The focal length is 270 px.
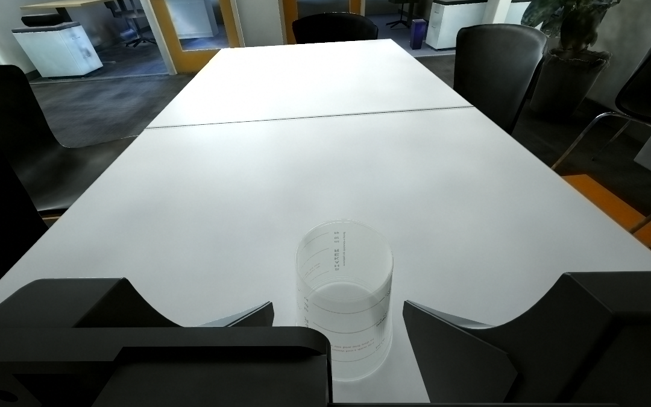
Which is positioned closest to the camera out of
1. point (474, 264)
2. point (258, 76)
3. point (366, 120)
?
point (474, 264)

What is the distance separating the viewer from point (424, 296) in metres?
0.285

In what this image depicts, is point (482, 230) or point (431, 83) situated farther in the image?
point (431, 83)

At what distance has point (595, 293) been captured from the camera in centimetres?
4.6

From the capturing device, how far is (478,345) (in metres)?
0.080

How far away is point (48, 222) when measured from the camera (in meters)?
1.443

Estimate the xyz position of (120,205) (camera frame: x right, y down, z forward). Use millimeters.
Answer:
(-311, 2, 409)

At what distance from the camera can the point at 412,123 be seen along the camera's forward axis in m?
0.566

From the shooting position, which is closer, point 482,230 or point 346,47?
point 482,230

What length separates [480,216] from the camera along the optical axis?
1.195 ft

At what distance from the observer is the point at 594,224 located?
1.137 ft

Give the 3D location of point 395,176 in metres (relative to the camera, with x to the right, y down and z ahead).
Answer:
(0.114, -0.046, 0.435)

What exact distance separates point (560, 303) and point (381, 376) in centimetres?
22.2

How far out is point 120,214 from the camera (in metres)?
0.395

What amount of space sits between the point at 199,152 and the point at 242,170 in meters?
0.120

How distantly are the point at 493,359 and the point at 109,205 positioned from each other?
503 mm

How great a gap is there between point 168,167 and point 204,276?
264mm
